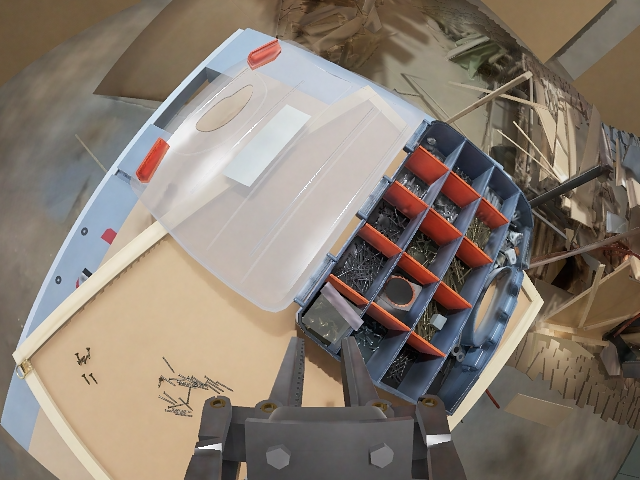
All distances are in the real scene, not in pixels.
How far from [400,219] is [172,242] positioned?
0.252m

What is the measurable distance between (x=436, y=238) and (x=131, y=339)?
13.99 inches

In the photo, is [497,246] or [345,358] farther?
[497,246]

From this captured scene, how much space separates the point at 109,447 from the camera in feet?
0.781

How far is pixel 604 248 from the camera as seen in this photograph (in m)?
0.640

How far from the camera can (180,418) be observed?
267 mm

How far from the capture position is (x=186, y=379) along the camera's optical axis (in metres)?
0.277

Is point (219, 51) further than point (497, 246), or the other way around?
point (219, 51)

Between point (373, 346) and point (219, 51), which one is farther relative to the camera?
point (219, 51)

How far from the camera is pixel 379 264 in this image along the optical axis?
31.3 cm

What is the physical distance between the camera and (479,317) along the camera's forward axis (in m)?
0.355

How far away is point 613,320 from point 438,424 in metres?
1.280

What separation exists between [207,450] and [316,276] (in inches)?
7.81

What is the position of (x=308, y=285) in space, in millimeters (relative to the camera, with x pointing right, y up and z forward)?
(-10, -39, 267)

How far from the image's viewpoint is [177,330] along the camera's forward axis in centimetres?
29.0

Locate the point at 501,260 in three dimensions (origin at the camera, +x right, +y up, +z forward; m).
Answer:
(0.228, -0.026, 0.349)

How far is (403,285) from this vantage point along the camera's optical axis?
1.029ft
